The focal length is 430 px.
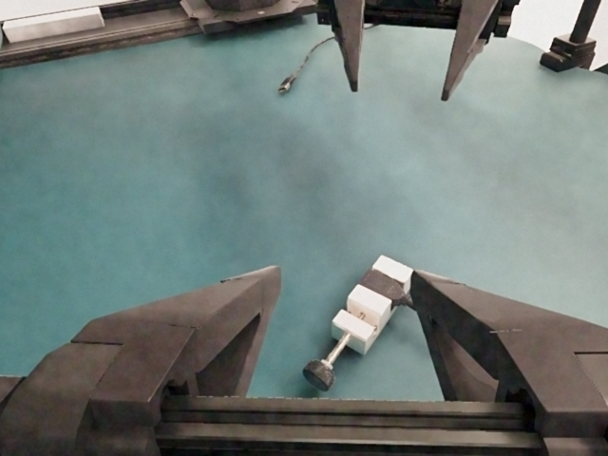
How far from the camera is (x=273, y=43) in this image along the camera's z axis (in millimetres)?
653

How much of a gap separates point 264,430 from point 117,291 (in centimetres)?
28.0

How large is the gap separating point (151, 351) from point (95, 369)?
1.0 cm

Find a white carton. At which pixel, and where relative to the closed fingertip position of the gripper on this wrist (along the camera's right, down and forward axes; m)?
[54,22], offset (-0.421, -0.354, 0.560)

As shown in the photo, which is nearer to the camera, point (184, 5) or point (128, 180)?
point (128, 180)

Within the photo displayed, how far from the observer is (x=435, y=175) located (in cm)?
39.8

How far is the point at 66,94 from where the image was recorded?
56.9 cm

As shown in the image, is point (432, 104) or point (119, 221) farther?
point (432, 104)

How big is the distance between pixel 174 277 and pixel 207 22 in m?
0.472

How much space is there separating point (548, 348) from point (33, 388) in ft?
0.320

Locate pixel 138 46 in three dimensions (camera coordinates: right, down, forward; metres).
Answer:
(-0.255, -0.281, 0.677)

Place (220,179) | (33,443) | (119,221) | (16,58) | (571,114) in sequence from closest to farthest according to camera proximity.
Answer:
1. (33,443)
2. (119,221)
3. (220,179)
4. (571,114)
5. (16,58)

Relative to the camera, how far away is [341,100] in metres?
0.513

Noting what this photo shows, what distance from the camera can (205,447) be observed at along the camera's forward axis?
0.080 meters

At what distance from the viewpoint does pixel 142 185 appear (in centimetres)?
41.8

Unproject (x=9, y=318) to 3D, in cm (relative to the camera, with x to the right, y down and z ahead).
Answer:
(-20.8, 6.4, 31.6)

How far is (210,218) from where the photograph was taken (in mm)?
377

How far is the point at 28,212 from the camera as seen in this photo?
40.1cm

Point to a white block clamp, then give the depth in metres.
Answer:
(364, 312), 0.272 metres
